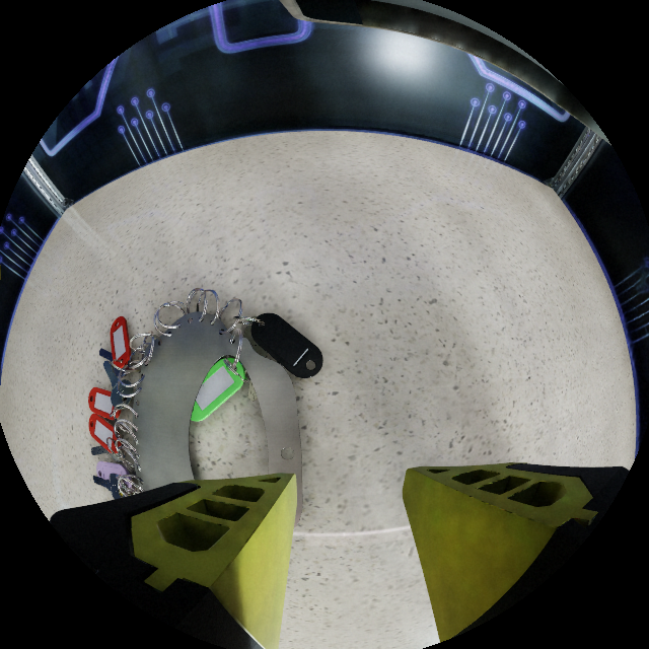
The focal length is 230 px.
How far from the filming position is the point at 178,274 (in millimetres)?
163

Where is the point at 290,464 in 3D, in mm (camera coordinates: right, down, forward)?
(-18, 76, 109)

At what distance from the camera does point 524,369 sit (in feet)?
0.43

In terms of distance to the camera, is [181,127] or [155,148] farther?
[155,148]

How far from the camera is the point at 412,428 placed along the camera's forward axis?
122mm

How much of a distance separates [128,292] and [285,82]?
34.8 centimetres

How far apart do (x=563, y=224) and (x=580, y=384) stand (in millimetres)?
272

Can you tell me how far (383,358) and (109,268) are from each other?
283 mm

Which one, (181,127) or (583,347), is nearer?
(583,347)

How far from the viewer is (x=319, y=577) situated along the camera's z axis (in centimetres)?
8.4

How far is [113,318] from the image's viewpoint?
0.15 m

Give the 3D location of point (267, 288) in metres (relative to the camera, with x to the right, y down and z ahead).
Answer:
(-0.039, -0.025, 0.156)

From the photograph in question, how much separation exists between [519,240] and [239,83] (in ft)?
1.41

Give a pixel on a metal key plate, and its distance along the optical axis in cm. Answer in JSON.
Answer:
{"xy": [189, 361], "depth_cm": 12.9}

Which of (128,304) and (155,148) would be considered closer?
(128,304)

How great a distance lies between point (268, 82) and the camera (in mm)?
201

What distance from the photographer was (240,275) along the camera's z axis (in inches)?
6.31

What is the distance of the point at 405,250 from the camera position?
168 millimetres
